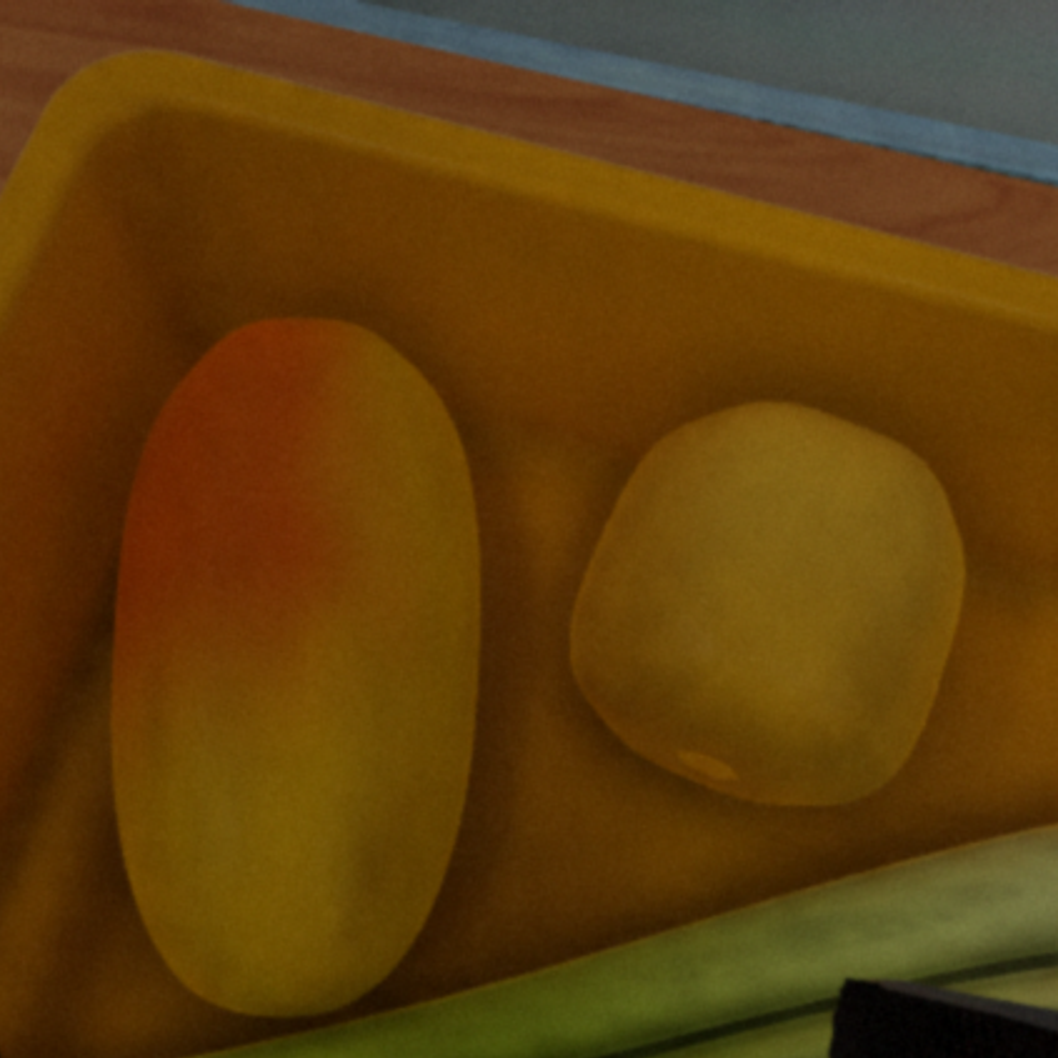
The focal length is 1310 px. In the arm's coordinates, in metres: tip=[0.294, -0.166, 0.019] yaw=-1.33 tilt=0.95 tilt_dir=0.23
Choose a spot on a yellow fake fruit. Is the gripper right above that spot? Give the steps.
Yellow fake fruit: at (779, 579)
Spot straight below the gripper: (406, 1042)
Gap right in the image ≈ 0.056 m
Gap up in the image ≈ 0.065 m
Image right, in the arm's axes = (cos(yaw), sin(yaw)) = (cos(-1.33), sin(-1.33)) = (0.238, -0.971)
Image up, in the arm's axes = (-sin(yaw), cos(yaw)) = (0.971, 0.238)
Move = gap right × image right + gap up × image up = 0.056 × (0.238, -0.971) + 0.065 × (0.971, 0.238) = (0.076, -0.039) m
Target = tip + move = (0.294, -0.166) + (0.076, -0.039) = (0.370, -0.205) m
Length of the move = √(0.076² + (-0.039)²) = 0.085 m
Lined up (within 0.02 m)? 0.085 ≥ 0.02, so no
